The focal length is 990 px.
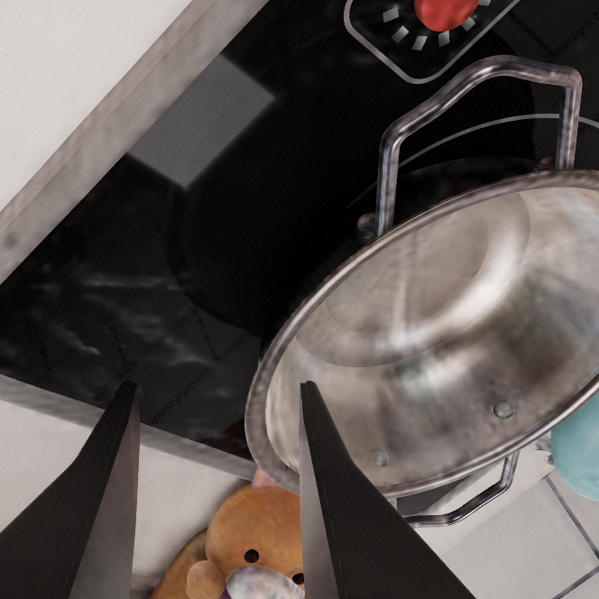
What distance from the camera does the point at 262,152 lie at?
0.187m

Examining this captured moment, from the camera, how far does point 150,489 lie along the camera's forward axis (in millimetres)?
260

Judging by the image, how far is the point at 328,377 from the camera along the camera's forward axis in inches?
9.44

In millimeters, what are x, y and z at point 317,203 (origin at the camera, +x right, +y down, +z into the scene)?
(4, -20, 203)

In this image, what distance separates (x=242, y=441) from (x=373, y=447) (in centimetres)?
3.4

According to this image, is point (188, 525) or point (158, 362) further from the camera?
point (188, 525)

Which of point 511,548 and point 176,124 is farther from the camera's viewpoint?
point 511,548

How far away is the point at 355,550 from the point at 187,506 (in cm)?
13.8

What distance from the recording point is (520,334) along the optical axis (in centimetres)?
24.9

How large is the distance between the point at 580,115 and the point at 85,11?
0.362 feet

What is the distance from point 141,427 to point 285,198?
0.070m

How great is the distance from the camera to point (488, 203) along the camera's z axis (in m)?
0.222

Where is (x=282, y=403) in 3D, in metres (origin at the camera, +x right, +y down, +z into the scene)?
(-0.004, 0.024, 0.225)

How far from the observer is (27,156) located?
0.172 metres

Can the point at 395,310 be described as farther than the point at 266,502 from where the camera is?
No

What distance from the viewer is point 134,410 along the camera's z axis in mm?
184

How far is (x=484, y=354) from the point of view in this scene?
25.2 cm
